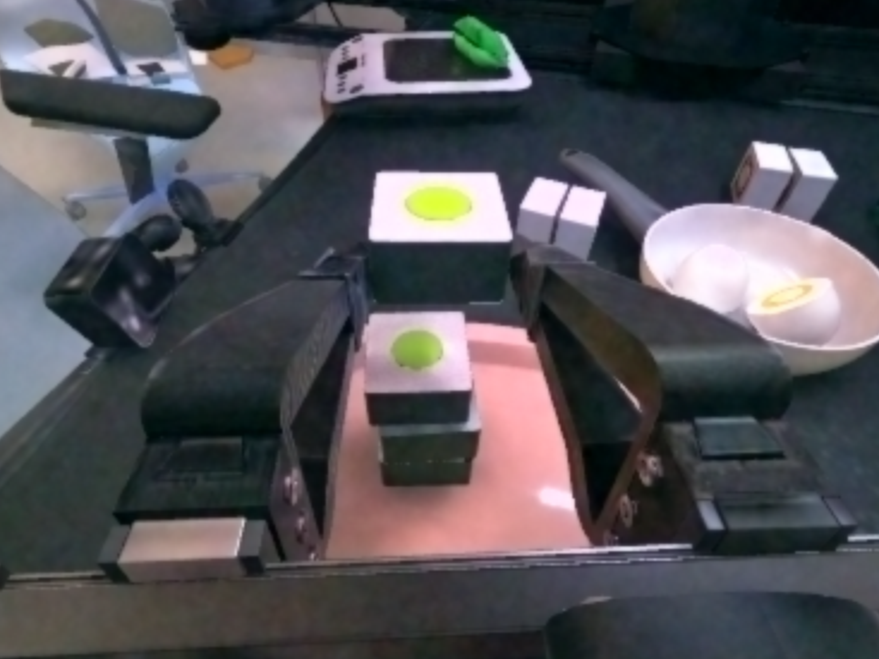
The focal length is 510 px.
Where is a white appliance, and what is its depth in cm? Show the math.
Position in the image: (415, 80)
Edge pixels: (326, 76), (526, 70)
Apparent span = √((526 − 326)² + (76 − 70)²) = 200 px
Actual span ≈ 18.6 cm
Distance = focal length × actual span ÷ apparent span = 510 × 18.6 ÷ 200 = 47.4 cm
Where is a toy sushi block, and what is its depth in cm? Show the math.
Position in the image: (417, 367)
Edge pixels: (417, 312), (417, 423)
Apparent span = 423 − 312 = 111 px
Actual span ≈ 4.1 cm
Distance = focal length × actual span ÷ apparent span = 510 × 4.1 ÷ 111 = 18.8 cm
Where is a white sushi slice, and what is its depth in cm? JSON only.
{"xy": [760, 180], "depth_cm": 33.9}
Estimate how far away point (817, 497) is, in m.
0.07
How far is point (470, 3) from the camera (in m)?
0.68
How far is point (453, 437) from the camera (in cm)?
18.5
